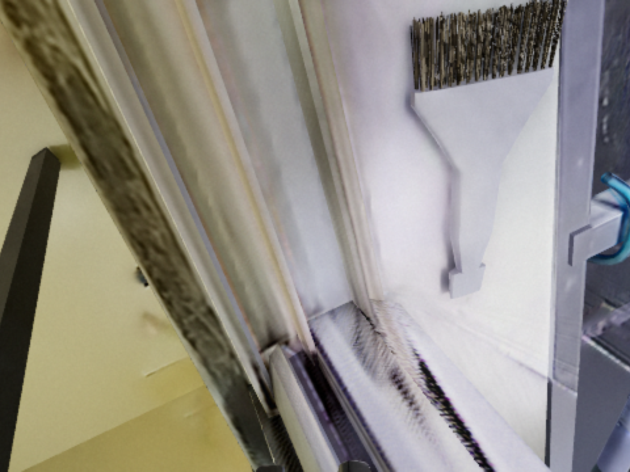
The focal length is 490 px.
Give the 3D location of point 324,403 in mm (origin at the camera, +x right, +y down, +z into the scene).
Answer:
(4, 72, 212)

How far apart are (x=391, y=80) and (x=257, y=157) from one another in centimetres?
7.2

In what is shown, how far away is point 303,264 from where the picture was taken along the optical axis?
0.222m

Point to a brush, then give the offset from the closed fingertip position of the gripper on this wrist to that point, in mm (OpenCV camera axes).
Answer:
[481,114], offset (76, -102, 133)

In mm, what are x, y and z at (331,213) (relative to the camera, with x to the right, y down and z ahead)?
(7, -10, 213)

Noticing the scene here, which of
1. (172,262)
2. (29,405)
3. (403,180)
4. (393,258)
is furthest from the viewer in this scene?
(29,405)

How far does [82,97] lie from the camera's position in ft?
0.548

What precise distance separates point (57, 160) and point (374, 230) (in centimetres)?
101.9

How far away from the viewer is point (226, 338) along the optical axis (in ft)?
0.764

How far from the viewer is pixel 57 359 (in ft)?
4.322

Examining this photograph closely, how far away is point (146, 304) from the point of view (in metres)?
1.343

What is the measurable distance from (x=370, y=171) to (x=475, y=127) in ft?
0.168

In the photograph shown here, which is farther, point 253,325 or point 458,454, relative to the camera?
point 253,325

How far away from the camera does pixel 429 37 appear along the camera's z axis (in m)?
0.206

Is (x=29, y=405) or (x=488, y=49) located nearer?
(x=488, y=49)

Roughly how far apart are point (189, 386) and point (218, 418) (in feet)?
0.531

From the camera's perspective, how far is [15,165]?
41.76 inches

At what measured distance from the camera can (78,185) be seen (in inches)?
44.49
